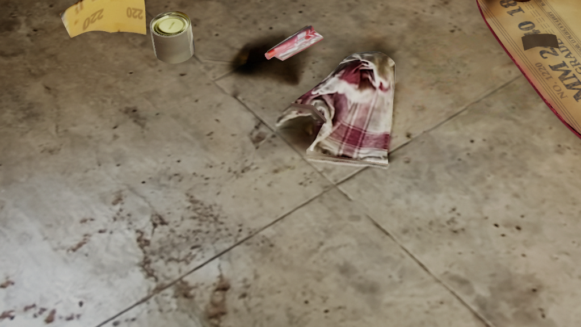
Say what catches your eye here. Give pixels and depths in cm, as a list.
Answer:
- maroon checked cloth [363,95]: 244.1 cm
- small lidded tin [174,53]: 256.1 cm

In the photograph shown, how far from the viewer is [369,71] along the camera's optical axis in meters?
2.456

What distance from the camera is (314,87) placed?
8.131ft

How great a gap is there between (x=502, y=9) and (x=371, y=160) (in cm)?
48.8

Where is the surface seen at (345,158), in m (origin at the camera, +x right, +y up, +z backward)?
(0.101, 0.010, -2.362)

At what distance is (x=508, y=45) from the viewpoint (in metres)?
2.534

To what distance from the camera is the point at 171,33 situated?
2.543 metres

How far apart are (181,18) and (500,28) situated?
63.4 centimetres

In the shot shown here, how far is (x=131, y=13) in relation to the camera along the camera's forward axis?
2.644 metres

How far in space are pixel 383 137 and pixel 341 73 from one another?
16.3 centimetres

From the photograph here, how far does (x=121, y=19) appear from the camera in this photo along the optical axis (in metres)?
2.637

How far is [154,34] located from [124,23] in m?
0.117

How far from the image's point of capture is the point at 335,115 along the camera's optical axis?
2.428 meters

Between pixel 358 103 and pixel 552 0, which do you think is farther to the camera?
pixel 552 0

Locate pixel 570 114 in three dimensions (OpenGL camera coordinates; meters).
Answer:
(0.515, 0.089, -2.388)

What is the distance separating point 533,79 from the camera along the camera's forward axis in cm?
246.2
